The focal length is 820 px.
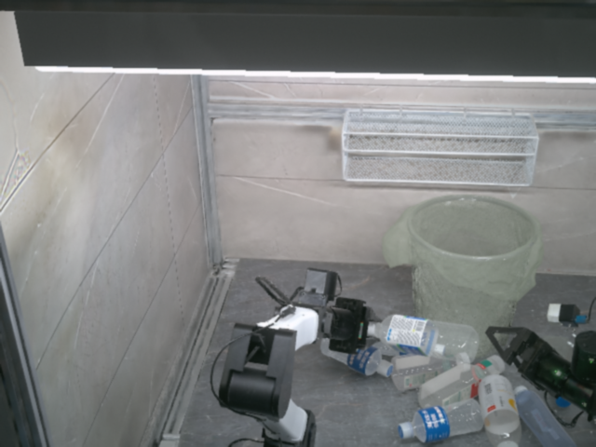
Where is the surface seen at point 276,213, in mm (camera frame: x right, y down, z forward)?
(-57, -25, 2118)

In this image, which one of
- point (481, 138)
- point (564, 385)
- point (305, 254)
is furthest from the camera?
point (305, 254)

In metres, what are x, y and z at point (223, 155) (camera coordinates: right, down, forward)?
(-0.186, -0.170, 2.051)

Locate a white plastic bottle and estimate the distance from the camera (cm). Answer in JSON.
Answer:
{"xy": [505, 412], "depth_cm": 154.3}

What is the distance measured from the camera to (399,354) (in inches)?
69.28

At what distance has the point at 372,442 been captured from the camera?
1575mm

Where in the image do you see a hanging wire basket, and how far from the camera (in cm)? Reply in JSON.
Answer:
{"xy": [530, 135], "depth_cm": 187.1}

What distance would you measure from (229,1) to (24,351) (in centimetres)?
54.8

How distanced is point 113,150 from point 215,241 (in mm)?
746

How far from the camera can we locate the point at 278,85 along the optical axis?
76.07 inches

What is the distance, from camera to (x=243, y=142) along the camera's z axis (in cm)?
202.5

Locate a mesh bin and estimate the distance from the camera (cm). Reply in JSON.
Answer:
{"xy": [414, 291], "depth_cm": 178.2}

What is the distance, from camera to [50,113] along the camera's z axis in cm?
116.2

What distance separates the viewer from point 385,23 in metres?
0.754

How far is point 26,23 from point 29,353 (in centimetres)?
45.1

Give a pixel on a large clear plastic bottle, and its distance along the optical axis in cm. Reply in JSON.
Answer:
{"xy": [448, 334], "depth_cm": 148.5}

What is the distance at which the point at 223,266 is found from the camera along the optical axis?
2.199 m

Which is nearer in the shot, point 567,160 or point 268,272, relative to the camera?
point 567,160

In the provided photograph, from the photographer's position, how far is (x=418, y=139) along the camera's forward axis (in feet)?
6.440

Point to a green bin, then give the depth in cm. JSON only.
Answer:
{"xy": [473, 222], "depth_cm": 184.5}

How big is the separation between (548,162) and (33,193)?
1.282m

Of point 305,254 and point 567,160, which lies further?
point 305,254
